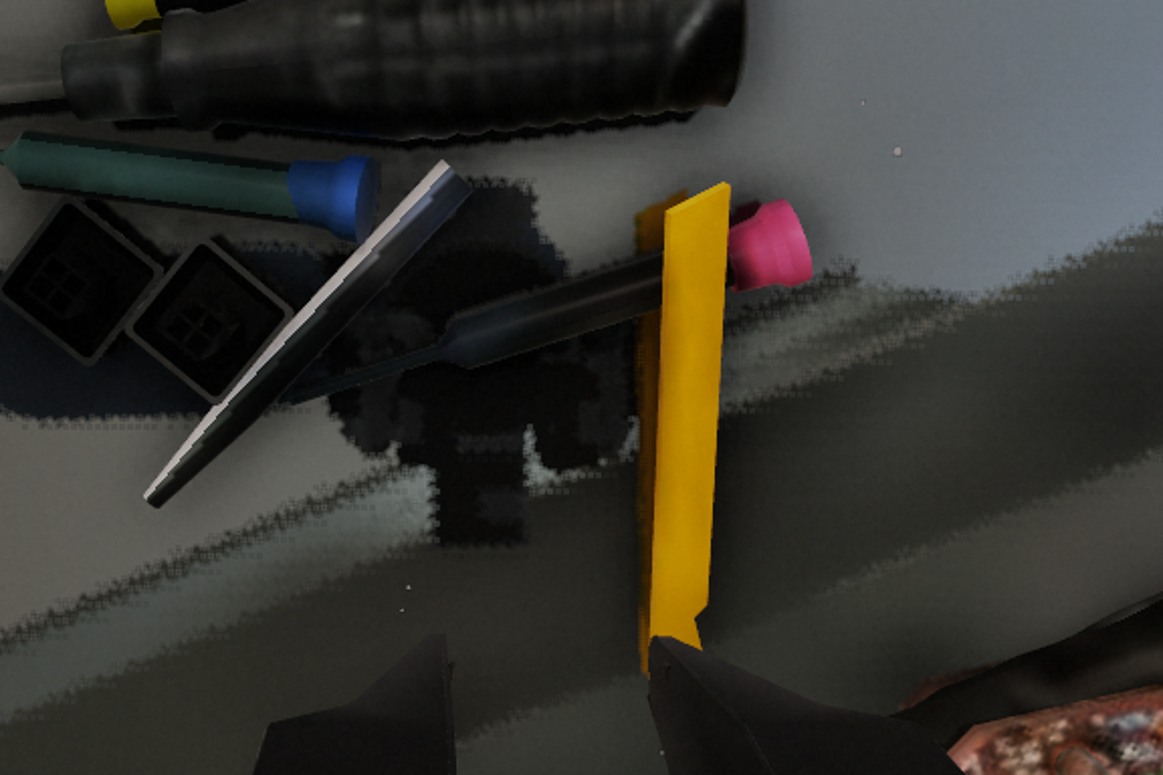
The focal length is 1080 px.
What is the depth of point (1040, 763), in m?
0.15
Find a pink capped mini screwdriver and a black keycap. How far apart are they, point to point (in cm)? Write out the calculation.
Pink capped mini screwdriver: at (614, 297), depth ~ 14.2 cm
Black keycap: at (208, 336), depth ~ 13.9 cm
Gap in the image plane ~ 5.3 cm
Depth gap = 14.2 - 13.9 = 0.3 cm
Distance = sqrt(gap in the image plane**2 + depth gap**2) = sqrt(5.3**2 + 0.3**2) = 5.3 cm
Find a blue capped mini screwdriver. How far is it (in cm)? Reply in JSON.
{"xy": [174, 180], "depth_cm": 13.9}
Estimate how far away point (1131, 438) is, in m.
0.15
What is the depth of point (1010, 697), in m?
0.16
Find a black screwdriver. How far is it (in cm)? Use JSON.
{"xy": [247, 53], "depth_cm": 12.9}
